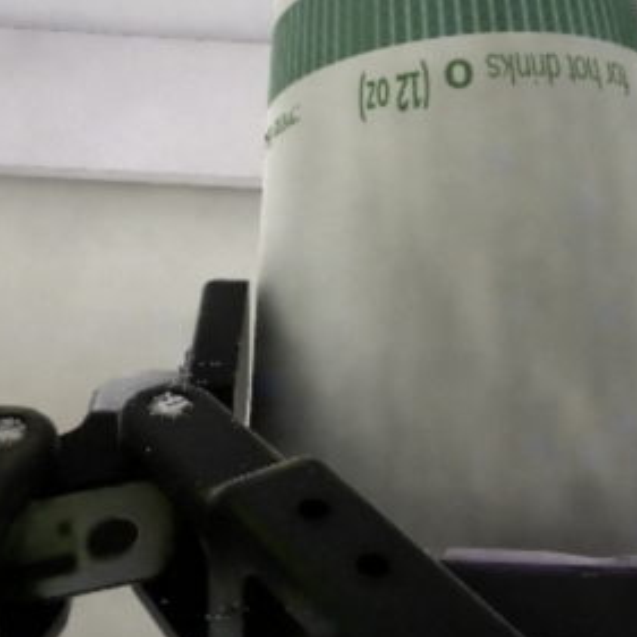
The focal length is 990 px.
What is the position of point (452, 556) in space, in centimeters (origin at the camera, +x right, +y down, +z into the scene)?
(1.3, 2.3, 10.0)

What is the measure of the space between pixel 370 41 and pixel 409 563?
0.263 ft

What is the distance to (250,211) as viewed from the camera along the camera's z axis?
687 mm

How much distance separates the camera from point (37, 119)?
0.650 meters

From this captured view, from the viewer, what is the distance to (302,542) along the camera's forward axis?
8.8 cm

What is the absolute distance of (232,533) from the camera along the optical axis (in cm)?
9.4

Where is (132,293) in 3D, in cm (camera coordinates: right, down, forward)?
(-12.7, -1.7, 66.8)

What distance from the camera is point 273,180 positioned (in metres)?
0.153

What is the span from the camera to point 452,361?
0.125m

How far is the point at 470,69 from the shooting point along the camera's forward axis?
0.439 feet

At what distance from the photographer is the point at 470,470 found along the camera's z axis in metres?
0.122

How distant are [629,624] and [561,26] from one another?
82 millimetres

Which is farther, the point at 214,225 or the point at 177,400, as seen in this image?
the point at 214,225

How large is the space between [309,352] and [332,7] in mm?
51

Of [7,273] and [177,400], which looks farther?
[7,273]

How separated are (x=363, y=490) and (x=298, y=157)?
50 millimetres

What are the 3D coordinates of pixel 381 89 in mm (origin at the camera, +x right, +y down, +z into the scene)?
(9, -32, 137)

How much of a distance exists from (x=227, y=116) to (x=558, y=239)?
56.2 cm

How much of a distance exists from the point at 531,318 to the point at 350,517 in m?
0.045

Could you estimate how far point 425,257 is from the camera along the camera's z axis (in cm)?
12.9
